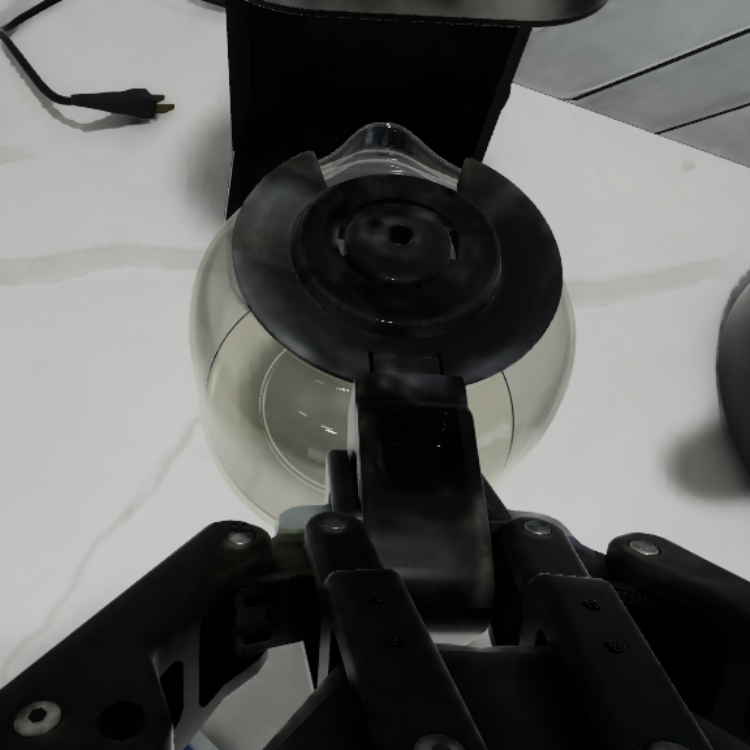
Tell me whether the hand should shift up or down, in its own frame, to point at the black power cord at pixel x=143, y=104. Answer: up
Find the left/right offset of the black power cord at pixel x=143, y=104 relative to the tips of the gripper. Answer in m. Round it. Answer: 0.12m to the left
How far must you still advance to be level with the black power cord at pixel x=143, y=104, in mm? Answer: 300mm
